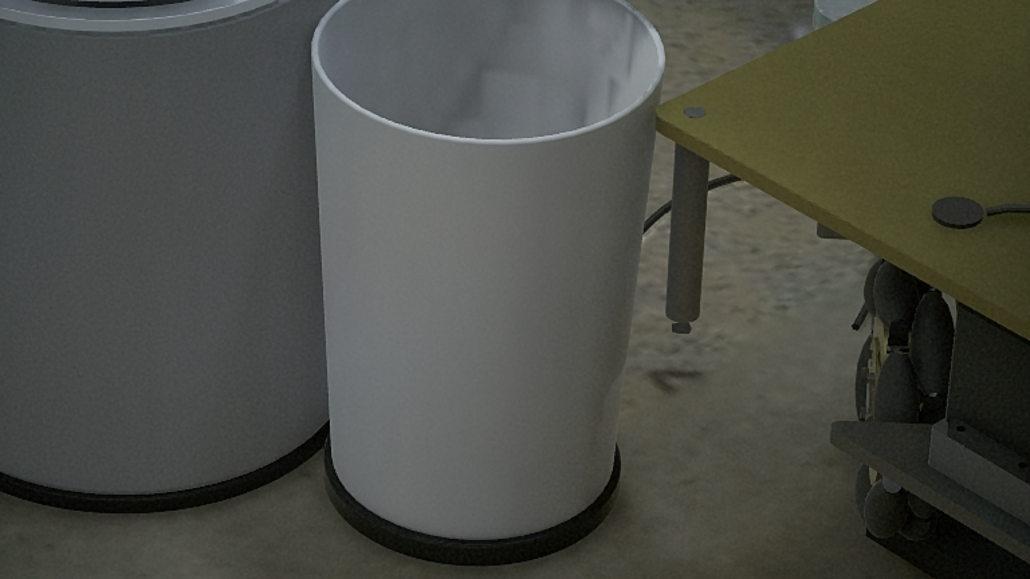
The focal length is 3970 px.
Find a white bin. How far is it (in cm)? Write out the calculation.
Location: (474, 145)
Edges: (323, 283), (637, 283)
Apparent span = 637 - 323 = 314 px
Physical span: about 18.0 cm
Depth = focal length * physical span / apparent span = 3970 * 18.0 / 314 = 227.6 cm
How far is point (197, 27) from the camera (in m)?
2.191
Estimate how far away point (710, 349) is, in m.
2.525
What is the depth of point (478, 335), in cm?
223.1
